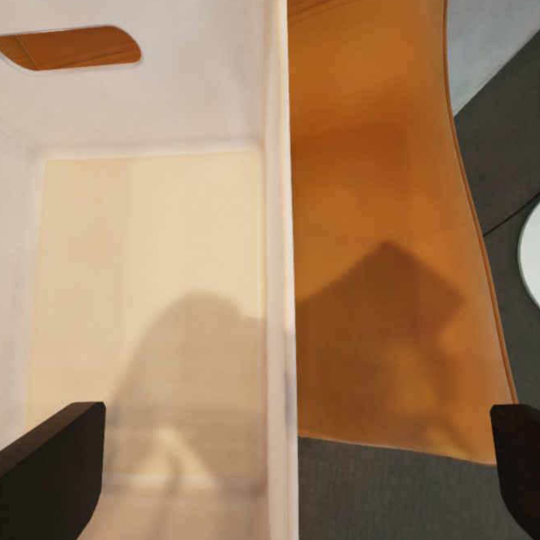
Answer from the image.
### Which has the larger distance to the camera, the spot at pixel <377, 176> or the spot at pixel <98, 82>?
spot at pixel <377, 176>

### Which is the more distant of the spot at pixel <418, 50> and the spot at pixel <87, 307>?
spot at pixel <87, 307>

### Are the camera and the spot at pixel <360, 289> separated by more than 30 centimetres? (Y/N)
N

